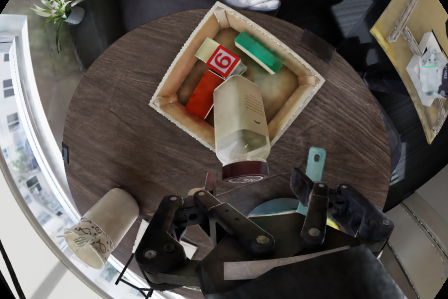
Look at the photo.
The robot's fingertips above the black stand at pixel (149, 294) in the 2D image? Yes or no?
Yes
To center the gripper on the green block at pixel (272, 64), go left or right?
Right
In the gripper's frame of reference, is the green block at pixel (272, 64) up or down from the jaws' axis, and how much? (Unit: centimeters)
11.0 centimeters up
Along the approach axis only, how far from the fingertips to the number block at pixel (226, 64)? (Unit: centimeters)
2.1 centimeters
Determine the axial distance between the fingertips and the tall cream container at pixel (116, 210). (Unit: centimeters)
6.1 centimeters
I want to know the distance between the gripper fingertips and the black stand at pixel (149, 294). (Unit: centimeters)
36.9 centimeters
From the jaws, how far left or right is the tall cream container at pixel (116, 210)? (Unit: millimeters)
210 millimeters to the left
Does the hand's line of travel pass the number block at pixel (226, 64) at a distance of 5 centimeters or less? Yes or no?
No
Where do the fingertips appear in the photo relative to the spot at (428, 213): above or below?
Above
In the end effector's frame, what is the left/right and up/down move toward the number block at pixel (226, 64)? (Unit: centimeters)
2.5 centimeters to the left / 10.5 centimeters up
